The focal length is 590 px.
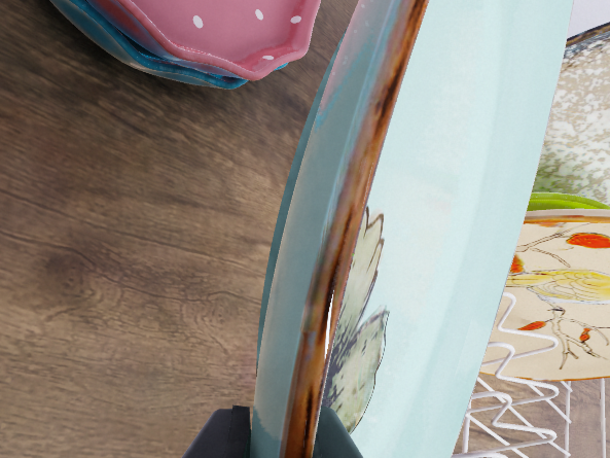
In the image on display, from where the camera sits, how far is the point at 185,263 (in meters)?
0.288

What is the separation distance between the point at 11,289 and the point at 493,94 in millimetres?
189

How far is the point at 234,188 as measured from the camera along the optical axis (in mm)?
322

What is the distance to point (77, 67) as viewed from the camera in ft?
0.854

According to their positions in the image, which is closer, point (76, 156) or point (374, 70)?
point (374, 70)

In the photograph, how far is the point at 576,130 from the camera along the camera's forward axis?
0.342m

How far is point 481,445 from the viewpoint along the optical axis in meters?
0.483

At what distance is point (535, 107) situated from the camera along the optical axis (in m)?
0.217

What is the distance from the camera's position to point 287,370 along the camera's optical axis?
6.4 cm

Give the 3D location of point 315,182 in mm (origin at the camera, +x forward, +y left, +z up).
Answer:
(65, -1, 5)

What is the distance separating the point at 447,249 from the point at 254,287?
0.153 metres

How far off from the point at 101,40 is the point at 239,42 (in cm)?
7.5

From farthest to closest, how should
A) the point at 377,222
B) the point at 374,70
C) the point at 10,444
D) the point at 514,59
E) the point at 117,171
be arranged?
the point at 117,171, the point at 10,444, the point at 514,59, the point at 377,222, the point at 374,70

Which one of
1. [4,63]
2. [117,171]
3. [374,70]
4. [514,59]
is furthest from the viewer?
[117,171]

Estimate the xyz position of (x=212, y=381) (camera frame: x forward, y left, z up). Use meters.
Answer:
(0.289, 0.046, -0.075)

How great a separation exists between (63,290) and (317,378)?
205 mm

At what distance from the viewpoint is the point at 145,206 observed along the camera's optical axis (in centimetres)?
27.6

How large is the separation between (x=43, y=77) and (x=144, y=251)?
3.45 inches

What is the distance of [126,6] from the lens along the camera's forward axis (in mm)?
231

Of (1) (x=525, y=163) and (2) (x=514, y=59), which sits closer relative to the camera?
(2) (x=514, y=59)

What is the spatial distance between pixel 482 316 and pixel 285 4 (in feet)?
0.704

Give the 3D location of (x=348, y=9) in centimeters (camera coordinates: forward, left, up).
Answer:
(44.3, -3.2, 16.5)

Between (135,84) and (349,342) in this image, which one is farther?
(135,84)
